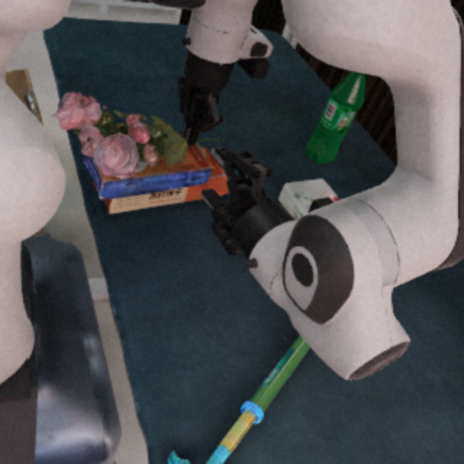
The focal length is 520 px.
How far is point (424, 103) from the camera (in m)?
0.439
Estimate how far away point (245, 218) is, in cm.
62.2
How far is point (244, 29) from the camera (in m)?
0.737
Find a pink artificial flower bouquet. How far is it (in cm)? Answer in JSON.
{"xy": [110, 148], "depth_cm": 77.1}
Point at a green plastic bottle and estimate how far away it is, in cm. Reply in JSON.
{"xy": [338, 109], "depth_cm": 102.4}
